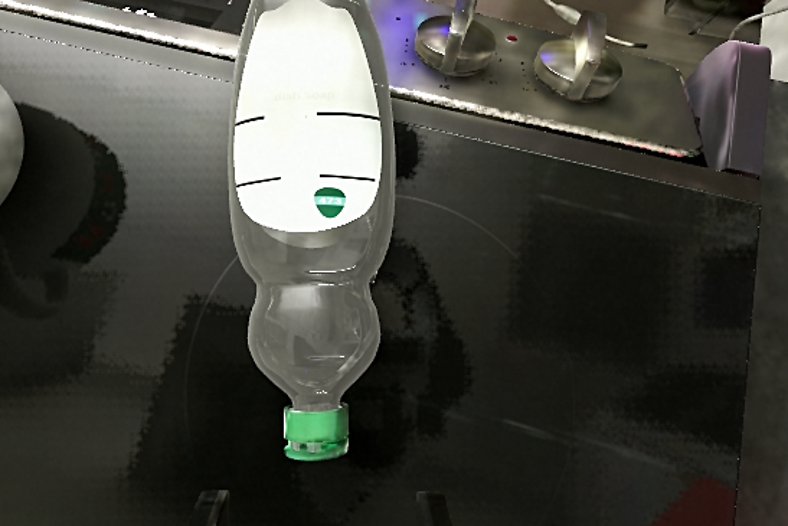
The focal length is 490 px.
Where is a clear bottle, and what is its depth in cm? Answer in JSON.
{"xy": [313, 221], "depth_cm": 22.7}
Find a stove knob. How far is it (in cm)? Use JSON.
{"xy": [458, 30], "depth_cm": 28.5}
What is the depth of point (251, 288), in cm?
27.7
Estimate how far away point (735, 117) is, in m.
0.284
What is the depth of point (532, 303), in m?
0.266
